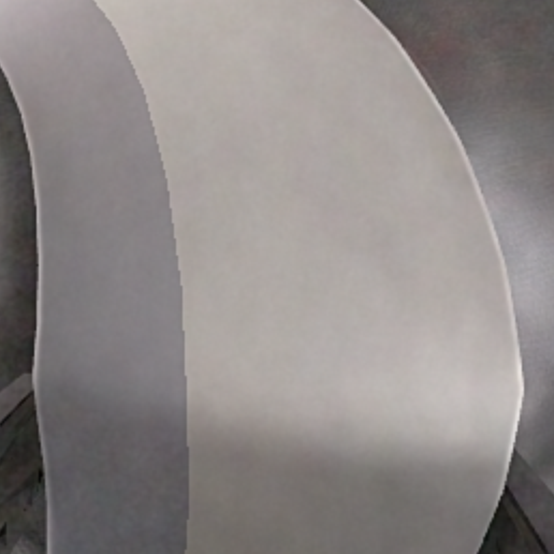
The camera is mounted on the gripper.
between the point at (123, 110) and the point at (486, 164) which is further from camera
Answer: the point at (486, 164)
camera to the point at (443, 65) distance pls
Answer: 10.5 centimetres
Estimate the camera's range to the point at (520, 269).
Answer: 11.3 centimetres
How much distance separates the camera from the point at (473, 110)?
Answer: 10.7 centimetres
